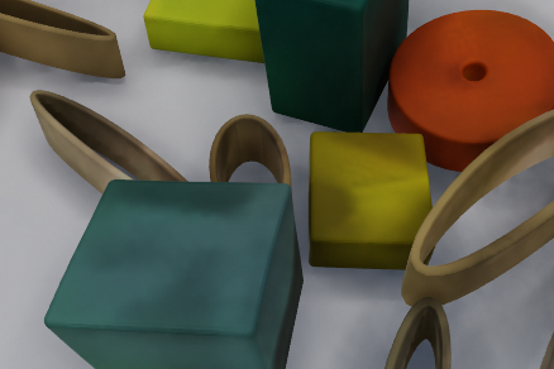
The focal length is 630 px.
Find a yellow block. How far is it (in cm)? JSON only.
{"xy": [352, 201], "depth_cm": 11.8}
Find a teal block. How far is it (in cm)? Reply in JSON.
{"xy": [178, 303], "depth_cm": 8.0}
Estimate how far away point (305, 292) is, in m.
0.120
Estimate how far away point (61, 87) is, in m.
0.155
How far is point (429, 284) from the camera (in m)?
0.098
